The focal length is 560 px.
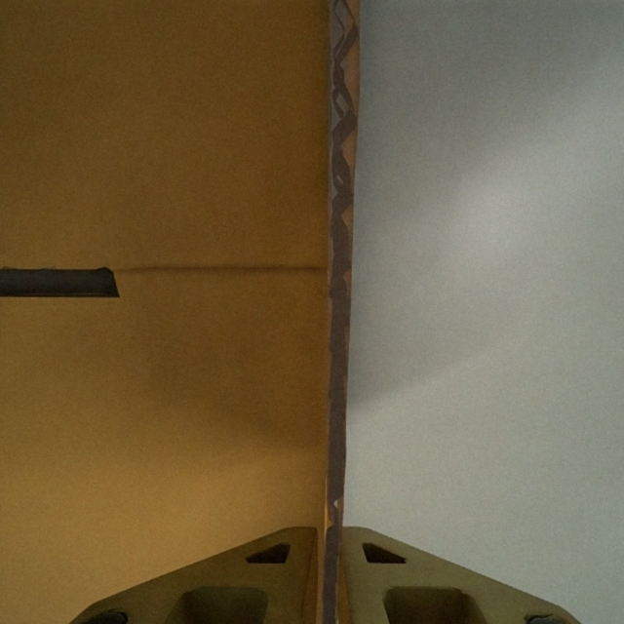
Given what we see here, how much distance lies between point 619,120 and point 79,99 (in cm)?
7.2

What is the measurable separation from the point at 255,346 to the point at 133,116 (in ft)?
0.126

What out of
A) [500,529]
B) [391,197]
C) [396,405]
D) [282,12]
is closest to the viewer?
[282,12]

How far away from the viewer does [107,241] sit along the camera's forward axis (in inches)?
3.18

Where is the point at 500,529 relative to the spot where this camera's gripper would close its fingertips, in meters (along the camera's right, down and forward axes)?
(0.039, 0.010, 0.034)

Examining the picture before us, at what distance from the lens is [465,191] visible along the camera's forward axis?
0.083 meters

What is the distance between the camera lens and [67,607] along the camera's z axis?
0.138 meters

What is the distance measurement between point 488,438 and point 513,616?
2.03 inches

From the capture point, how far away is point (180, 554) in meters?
0.123

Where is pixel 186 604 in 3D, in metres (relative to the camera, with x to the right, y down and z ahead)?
(-0.015, 0.035, 0.068)

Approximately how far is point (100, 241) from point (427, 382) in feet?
0.200

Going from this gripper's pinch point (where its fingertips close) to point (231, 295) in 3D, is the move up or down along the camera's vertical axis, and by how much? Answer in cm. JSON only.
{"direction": "up", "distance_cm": 4.2}

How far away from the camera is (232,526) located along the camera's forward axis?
0.383 ft

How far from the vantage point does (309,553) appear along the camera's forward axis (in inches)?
3.06

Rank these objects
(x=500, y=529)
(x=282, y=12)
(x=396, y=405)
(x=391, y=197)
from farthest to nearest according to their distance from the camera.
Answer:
(x=500, y=529) > (x=396, y=405) > (x=391, y=197) > (x=282, y=12)

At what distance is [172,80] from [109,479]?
0.077 metres

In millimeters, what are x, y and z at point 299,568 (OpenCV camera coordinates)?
(-2, 33, 73)

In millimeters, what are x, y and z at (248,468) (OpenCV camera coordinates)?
(-12, 30, 107)

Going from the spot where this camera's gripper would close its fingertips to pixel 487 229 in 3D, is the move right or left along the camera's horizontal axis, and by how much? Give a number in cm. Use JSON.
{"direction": "right", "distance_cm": 2.4}

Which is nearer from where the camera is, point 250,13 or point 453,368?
point 250,13

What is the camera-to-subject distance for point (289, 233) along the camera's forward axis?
0.079 metres

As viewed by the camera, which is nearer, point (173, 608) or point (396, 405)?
point (173, 608)

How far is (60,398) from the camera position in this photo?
98 millimetres

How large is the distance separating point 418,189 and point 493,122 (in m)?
0.014

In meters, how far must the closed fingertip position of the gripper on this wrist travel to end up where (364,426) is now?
0.025

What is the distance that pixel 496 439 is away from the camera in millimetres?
111
